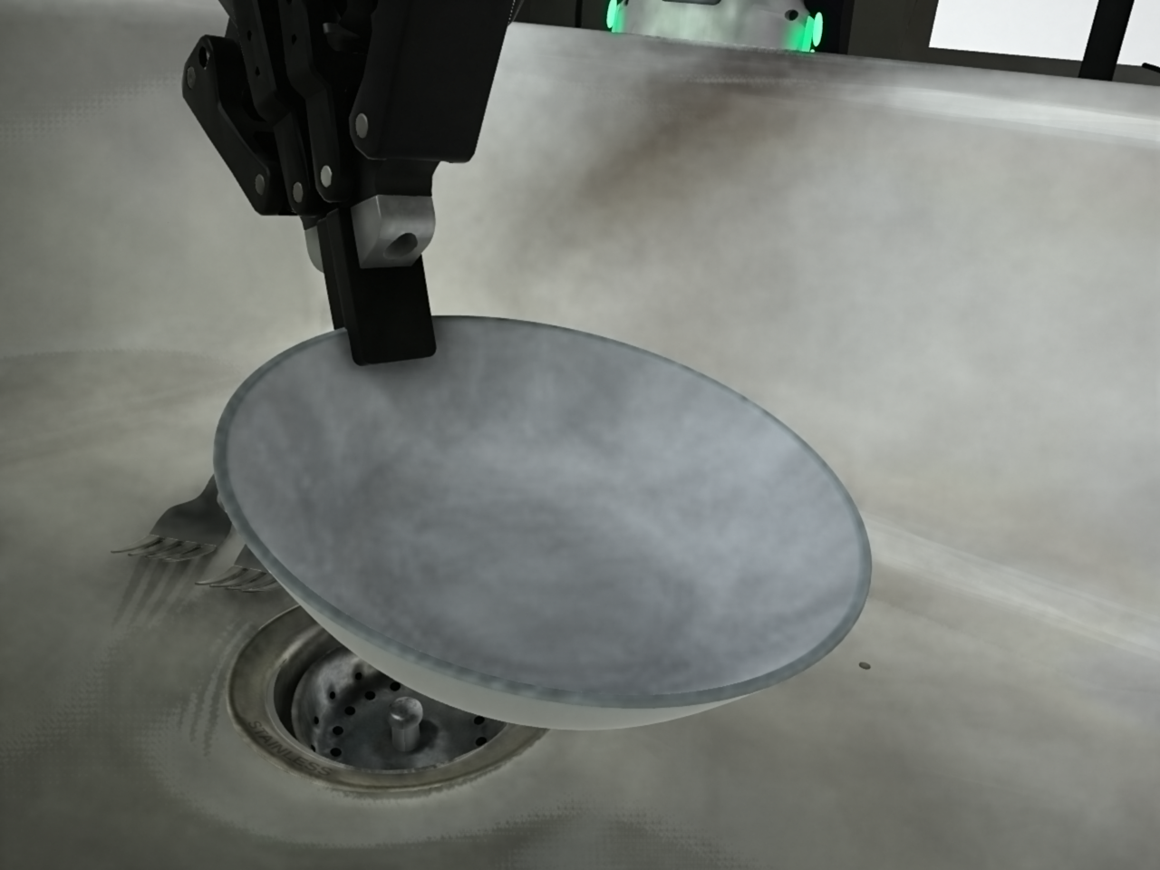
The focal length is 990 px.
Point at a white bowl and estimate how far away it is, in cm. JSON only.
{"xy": [739, 549], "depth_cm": 23.5}
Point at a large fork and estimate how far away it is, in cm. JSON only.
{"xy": [247, 561], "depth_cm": 38.4}
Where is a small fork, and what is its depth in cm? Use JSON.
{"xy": [199, 517], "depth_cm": 40.1}
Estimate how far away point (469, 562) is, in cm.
22.3
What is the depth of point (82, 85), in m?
0.453
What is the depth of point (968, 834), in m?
0.276
